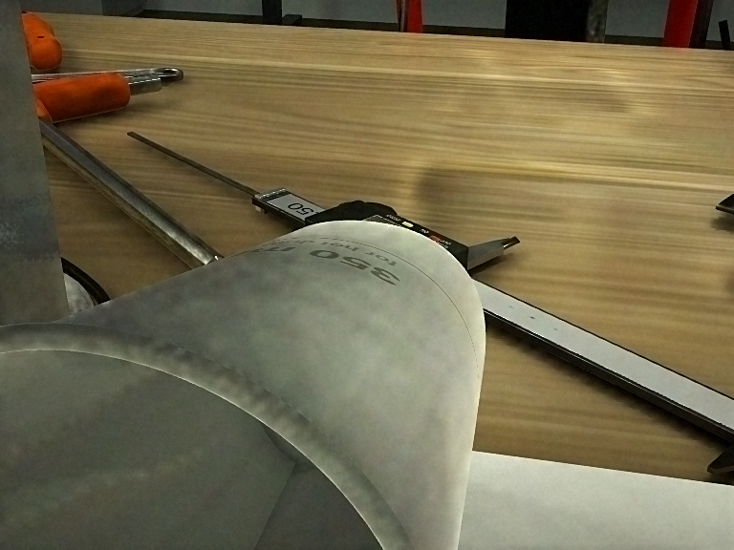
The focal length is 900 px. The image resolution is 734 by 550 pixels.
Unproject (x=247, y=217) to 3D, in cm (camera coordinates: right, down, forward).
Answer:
(-5.2, -2.5, 38.8)

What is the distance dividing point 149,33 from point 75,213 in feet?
1.094

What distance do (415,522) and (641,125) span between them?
17.34 inches

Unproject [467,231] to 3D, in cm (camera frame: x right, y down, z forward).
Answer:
(4.2, -1.8, 37.9)

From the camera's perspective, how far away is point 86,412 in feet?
0.541

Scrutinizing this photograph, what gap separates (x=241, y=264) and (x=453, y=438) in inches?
1.78

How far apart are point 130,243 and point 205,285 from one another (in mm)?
242

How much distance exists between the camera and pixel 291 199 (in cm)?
38.8

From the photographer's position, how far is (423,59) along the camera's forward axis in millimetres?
626

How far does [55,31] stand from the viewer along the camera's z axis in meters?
0.682

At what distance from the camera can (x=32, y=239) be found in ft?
0.684

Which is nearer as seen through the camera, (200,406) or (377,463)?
(377,463)

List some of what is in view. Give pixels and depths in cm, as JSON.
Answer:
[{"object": "silver digital caliper", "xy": [654, 375], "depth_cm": 27.3}]

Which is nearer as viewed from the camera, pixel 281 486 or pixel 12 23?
pixel 12 23

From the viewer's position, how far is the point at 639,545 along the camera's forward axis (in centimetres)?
19.8

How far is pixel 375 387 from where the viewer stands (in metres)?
0.120

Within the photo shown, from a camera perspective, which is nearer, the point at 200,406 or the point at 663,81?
the point at 200,406

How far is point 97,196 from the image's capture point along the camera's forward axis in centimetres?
40.6
